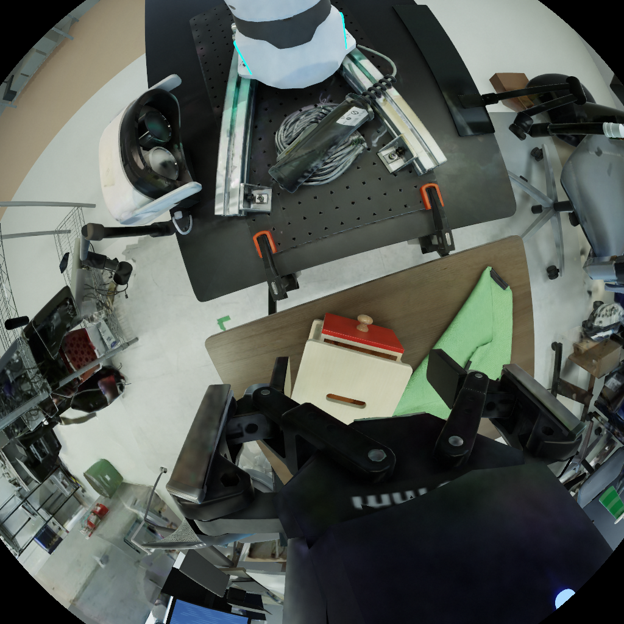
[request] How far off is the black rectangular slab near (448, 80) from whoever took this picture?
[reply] 28.9 cm
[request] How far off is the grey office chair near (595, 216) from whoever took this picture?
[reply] 45.8 cm
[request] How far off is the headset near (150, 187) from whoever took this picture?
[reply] 23.2 cm
